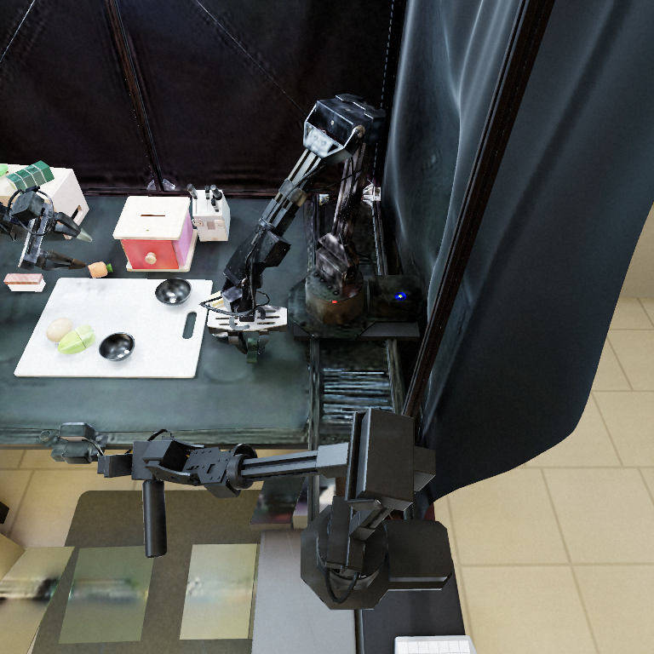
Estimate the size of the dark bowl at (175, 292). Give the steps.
True size ≈ 7.9 cm
Edges: (154, 292), (191, 292)
Size in the image = 191 - 154 = 37 px
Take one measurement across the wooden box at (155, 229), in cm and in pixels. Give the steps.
True size ≈ 18.3 cm
Edges: (155, 196), (155, 271)
Size in the image = 271 - 196 = 75 px
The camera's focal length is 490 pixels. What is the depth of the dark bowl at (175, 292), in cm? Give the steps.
Depth = focal length * true size / size in the image = 490 * 7.9 / 37 = 104.6 cm
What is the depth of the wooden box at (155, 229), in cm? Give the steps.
Depth = focal length * true size / size in the image = 490 * 18.3 / 75 = 119.6 cm
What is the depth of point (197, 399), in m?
0.968
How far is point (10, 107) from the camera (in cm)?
119.9
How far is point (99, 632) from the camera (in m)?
1.354
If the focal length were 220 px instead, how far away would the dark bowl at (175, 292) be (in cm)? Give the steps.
Depth = focal length * true size / size in the image = 220 * 7.9 / 37 = 47.0 cm
